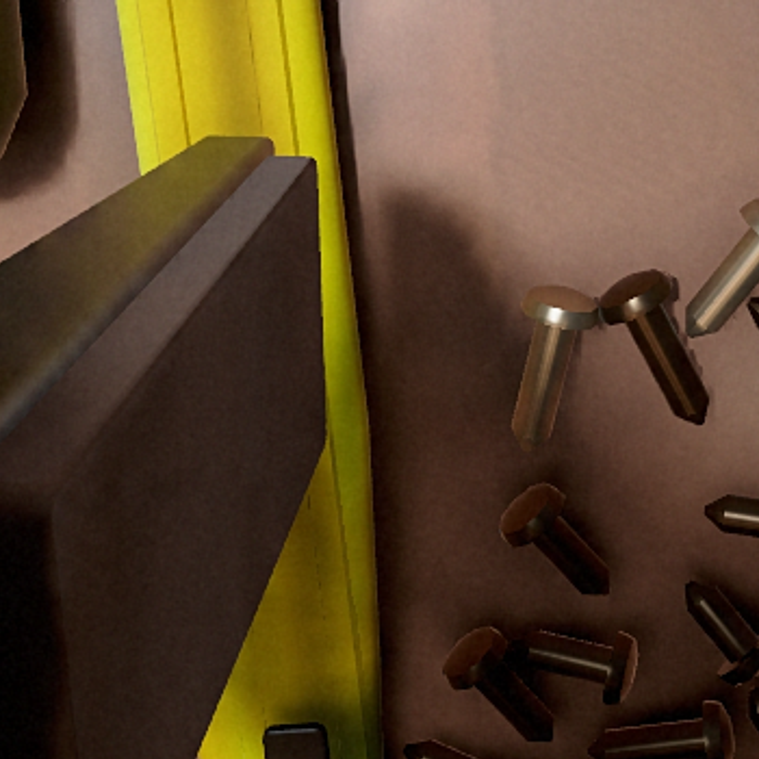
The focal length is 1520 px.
**Question:** hand lined up w/ the screw at pixel (562, 649) to within 2cm? Yes or no?
**Answer:** no

**Question:** How far left or right, up or down, and forward or back must the fingertips move to reach pixel (586, 3), in cm? Round it.
**Answer:** About 0cm left, 2cm up and 3cm forward.

**Question:** remaining gripper advance to the screw at pixel (562, 649), in cm? Round it.
**Answer:** 2cm in the pointing direction.

**Question:** Depth estimate for pixel (541, 293), please. In cm, please. Round it.
**Answer:** Close to 13cm.

**Question:** How far are the tips of the gripper jaws from pixel (673, 469), in cm? Round it.
**Answer:** My estimate: 4cm.

